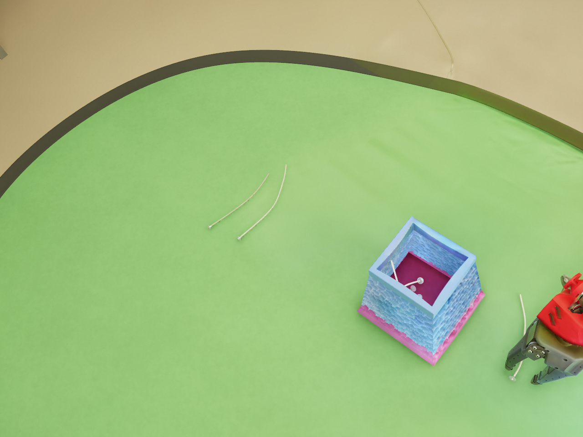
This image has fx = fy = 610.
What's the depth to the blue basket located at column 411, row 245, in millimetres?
Approximately 836 mm
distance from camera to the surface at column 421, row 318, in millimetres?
Approximately 733 mm
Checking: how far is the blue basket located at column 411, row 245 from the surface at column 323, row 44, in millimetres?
Approximately 1422 mm
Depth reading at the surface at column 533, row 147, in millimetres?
Approximately 947 mm
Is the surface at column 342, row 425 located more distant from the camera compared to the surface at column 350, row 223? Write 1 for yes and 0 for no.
0
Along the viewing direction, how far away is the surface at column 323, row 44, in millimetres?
Approximately 2106 mm
